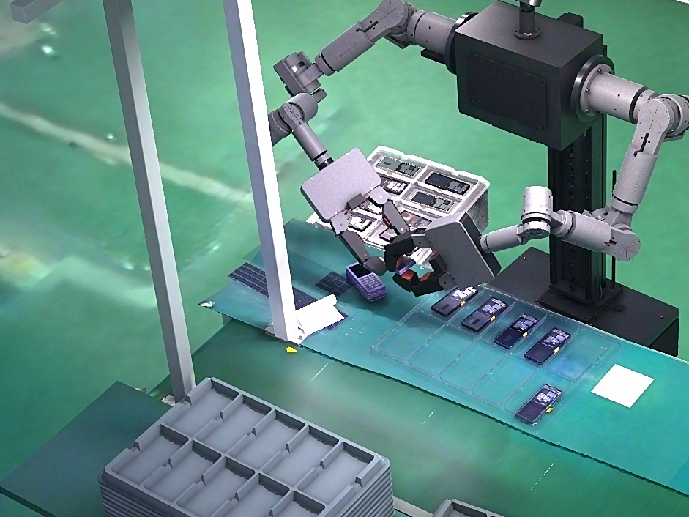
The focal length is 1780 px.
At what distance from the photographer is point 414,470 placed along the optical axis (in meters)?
4.039

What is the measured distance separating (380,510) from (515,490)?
334 millimetres

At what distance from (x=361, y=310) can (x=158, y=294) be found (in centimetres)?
71.3

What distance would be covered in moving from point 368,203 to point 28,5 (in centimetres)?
198.5

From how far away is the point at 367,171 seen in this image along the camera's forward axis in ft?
14.462

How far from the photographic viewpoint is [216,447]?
3.885m

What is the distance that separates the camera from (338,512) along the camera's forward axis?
3.699 meters

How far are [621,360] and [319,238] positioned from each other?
0.921 m

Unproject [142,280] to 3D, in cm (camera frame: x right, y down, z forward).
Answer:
(-67.7, 7.5, 597.6)

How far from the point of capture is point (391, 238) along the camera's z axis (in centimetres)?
431.9

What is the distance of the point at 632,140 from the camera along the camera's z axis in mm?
4183

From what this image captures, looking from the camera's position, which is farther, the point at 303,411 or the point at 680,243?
the point at 680,243

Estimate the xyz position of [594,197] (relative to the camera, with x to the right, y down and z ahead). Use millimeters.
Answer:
(673, -164, 4785)

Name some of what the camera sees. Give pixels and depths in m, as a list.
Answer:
- white post [236,9]: 3.812 m
- white slab [321,310]: 4.466 m
- white sheet [630,389]: 4.175 m
- tray [433,167]: 5.244 m

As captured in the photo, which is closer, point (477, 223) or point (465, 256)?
point (465, 256)

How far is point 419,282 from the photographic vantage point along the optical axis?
169.88 inches

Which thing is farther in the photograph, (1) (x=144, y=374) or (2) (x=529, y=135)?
(1) (x=144, y=374)

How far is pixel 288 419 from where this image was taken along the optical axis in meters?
3.917
